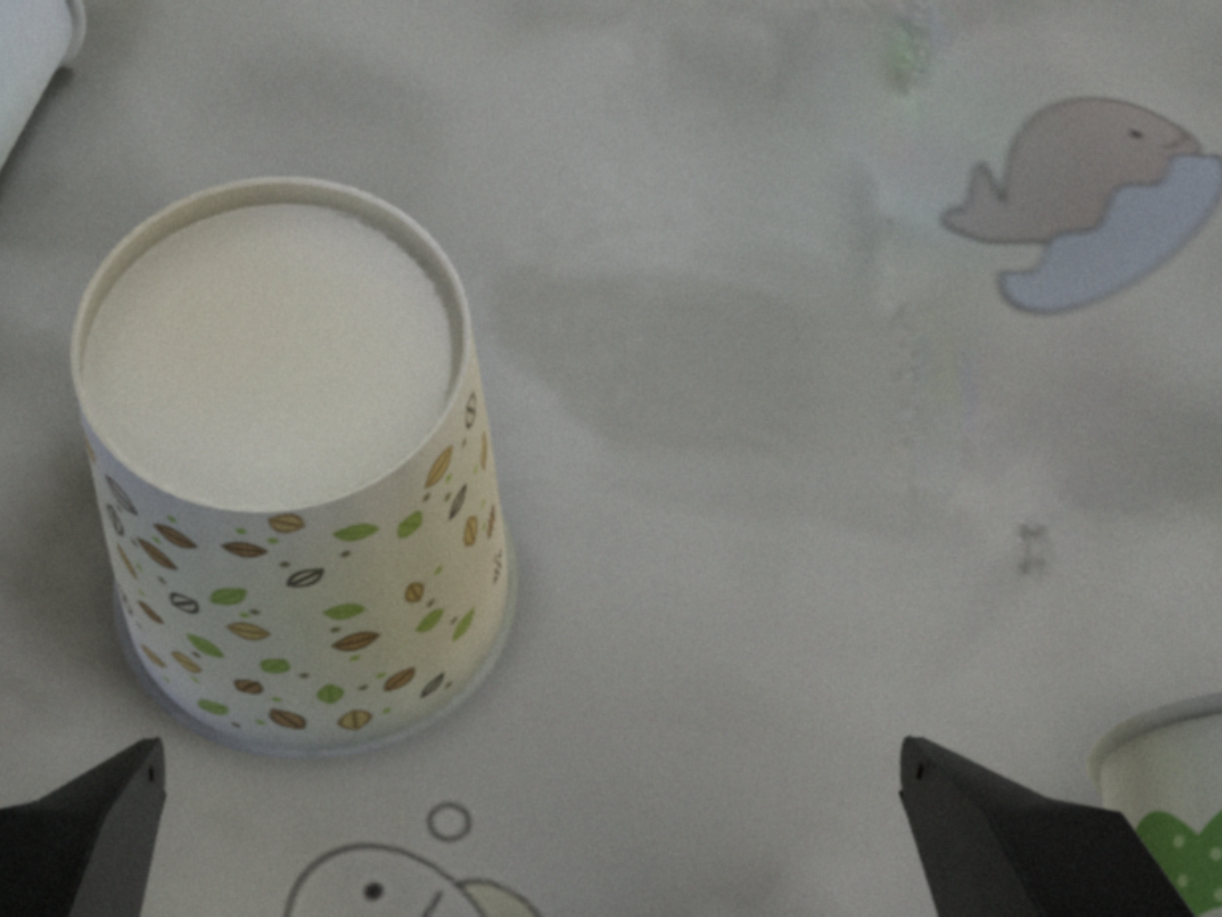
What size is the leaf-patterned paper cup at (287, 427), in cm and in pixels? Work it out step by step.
Real span ≈ 9.1 cm
Opposite edges: (245, 180), (344, 756)
Span in pixels = √((344 − 245)² + (756 − 180)²) = 584 px
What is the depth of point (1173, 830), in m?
0.255
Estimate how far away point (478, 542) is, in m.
0.285
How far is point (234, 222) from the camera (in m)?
0.276
